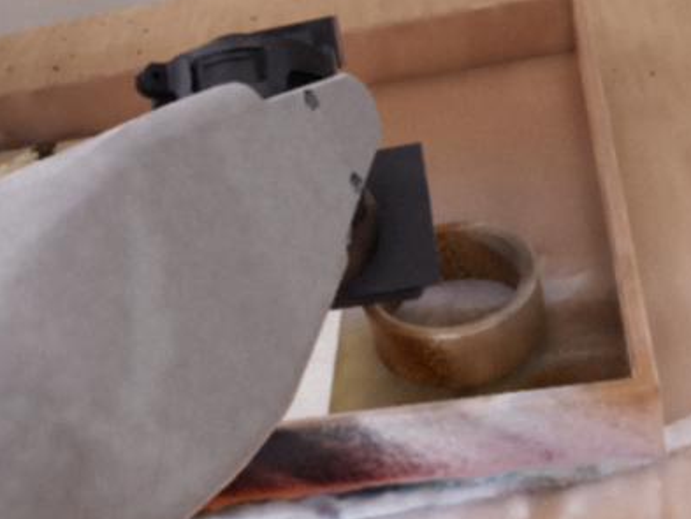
1. How far from the camera would you say the surface at <552, 384> is?
A) 56.8 cm
B) 26.4 cm
C) 122.2 cm
A
2. Could you estimate how far the brown tape roll at <443, 366> is from the camera?
A) 57.1 cm
B) 110.5 cm
A
3. What's the distance from my viewpoint to the surface at <108, 423>?
A) 25.0 cm
B) 13.6 cm
C) 84.6 cm
D) 45.9 cm
A
4. Camera distance of the surface at <92, 87>?
A) 86.0 cm
B) 161.3 cm
A
